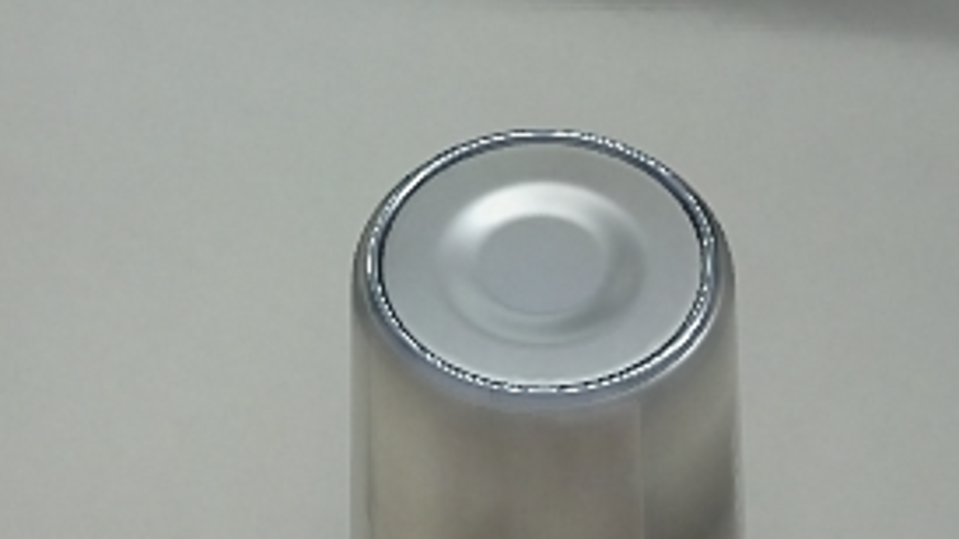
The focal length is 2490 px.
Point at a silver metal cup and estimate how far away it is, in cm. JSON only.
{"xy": [502, 463], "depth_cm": 29.6}
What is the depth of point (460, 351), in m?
0.296
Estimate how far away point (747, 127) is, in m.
0.460
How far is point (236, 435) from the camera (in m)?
0.424
